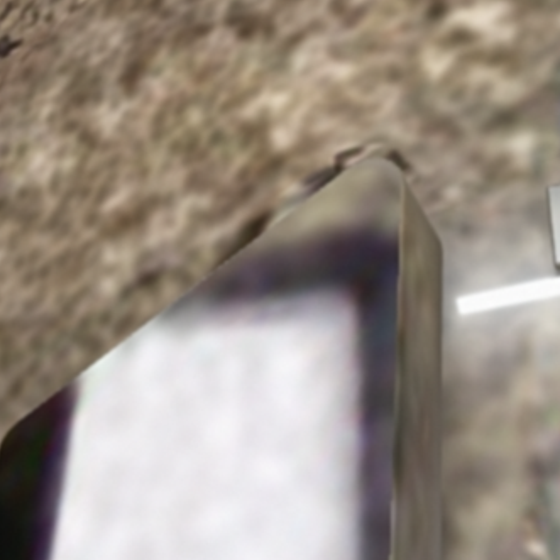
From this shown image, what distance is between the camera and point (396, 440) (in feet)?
0.297

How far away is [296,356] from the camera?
0.101 metres

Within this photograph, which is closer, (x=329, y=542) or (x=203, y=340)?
(x=329, y=542)

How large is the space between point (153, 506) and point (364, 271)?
0.144ft

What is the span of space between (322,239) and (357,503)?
3.9 cm

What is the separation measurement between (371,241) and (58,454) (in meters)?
0.056

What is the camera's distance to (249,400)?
0.335ft

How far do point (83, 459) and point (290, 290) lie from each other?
0.039m

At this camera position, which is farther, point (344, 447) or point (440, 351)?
point (440, 351)

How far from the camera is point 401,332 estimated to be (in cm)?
9.6

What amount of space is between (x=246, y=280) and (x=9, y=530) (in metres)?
0.050

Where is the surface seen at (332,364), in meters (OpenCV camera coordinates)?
(0.007, 0.012, 0.098)

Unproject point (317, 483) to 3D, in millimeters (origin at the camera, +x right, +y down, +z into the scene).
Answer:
(5, 26, 93)

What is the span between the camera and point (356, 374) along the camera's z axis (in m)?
0.096

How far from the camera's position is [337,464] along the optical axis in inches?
3.64

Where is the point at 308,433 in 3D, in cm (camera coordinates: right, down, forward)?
(0.4, 2.1, 9.6)

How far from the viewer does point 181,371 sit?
10.9 centimetres

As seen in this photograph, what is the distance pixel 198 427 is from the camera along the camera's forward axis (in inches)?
4.10

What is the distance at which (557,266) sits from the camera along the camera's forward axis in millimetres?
111
